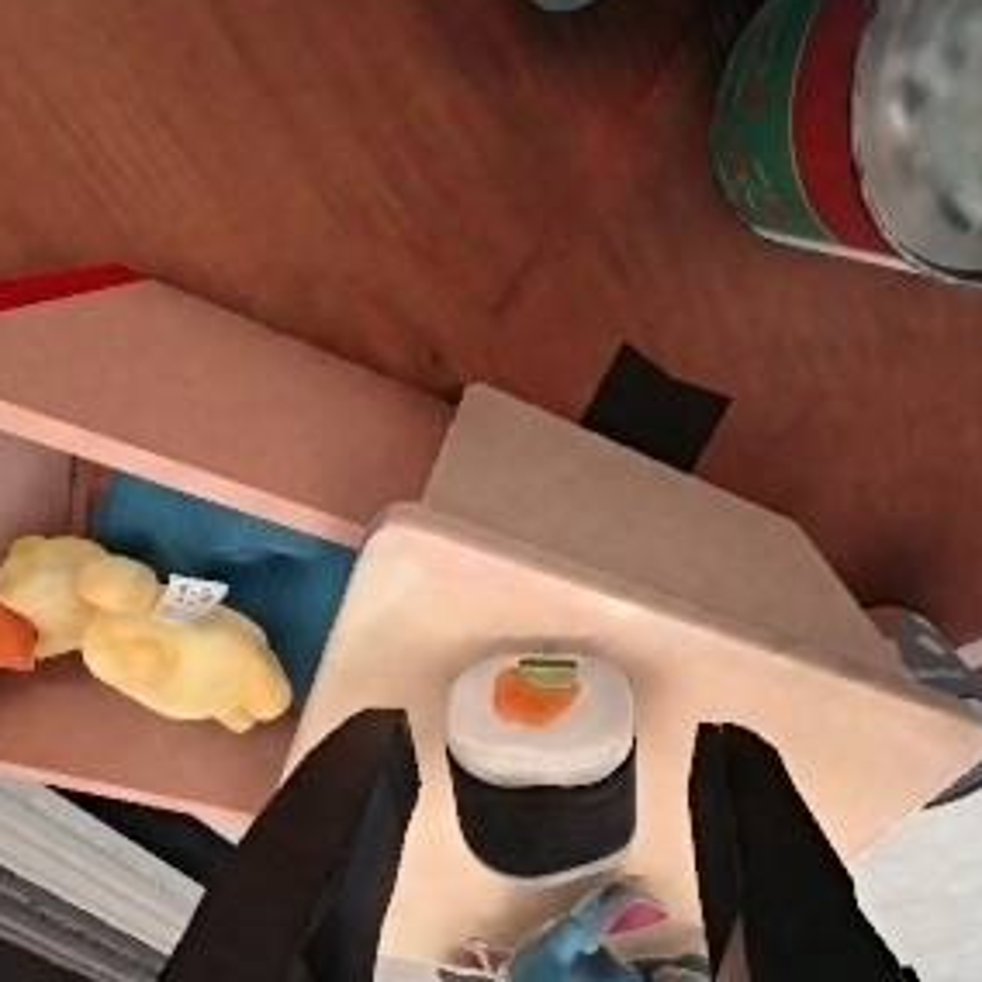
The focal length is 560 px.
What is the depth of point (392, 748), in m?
0.090
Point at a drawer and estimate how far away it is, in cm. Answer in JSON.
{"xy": [184, 382], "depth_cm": 12.7}
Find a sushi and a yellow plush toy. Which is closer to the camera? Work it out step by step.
Sushi: at (530, 738), depth ≈ 8.7 cm
Yellow plush toy: at (191, 669), depth ≈ 13.7 cm
Depths: 8.7 < 13.7
Answer: sushi
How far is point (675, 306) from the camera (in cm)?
17.4
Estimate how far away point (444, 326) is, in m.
0.174
